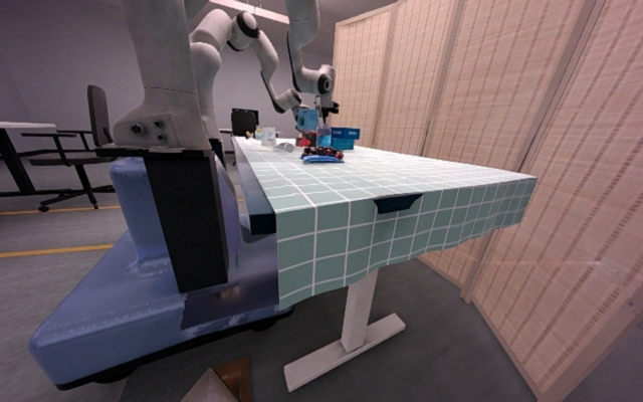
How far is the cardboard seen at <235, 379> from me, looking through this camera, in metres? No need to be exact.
It's roughly 0.67 metres from the lens.
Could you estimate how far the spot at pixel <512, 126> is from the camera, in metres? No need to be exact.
0.82 metres.
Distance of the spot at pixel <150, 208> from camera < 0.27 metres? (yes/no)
no
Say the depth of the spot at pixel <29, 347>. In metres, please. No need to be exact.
Roughly 0.47 metres.
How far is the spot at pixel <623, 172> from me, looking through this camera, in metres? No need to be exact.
It's about 0.50 metres away.
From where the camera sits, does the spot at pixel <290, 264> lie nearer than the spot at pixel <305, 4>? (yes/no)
yes
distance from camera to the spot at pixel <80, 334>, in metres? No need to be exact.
0.50 metres, roughly.
